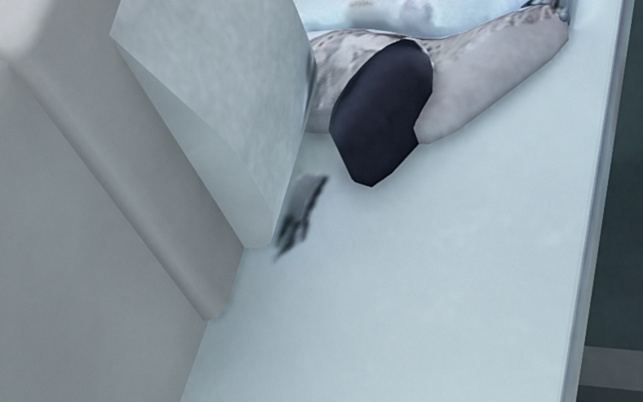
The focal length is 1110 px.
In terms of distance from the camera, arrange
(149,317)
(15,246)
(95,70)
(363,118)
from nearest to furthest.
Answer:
1. (15,246)
2. (95,70)
3. (149,317)
4. (363,118)

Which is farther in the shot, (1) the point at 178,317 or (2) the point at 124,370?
(1) the point at 178,317

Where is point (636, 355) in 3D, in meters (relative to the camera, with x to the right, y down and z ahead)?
(0.347, 0.170, 1.249)

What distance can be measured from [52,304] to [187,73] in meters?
0.119

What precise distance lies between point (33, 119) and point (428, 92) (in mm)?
235

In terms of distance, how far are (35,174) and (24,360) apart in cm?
7.3

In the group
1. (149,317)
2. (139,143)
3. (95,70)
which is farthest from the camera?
(149,317)

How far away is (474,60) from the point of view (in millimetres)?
597

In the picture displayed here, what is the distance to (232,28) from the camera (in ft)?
1.691

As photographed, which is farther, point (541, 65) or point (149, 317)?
point (541, 65)

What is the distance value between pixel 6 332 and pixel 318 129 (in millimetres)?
252

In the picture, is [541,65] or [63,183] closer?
[63,183]

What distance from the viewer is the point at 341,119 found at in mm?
579

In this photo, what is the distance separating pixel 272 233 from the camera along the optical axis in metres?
0.567

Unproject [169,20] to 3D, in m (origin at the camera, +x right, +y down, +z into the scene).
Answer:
(-0.067, -0.079, 0.484)

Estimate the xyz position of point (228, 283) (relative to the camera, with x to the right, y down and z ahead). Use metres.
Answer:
(-0.048, 0.042, 0.570)

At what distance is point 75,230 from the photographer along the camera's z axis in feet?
1.497

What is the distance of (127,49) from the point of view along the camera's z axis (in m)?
0.462

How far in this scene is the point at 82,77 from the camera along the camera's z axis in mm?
438

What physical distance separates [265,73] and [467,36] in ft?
0.438

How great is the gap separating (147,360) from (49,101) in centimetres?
14.7

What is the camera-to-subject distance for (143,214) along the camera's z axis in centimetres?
49.2

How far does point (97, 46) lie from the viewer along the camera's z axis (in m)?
0.448
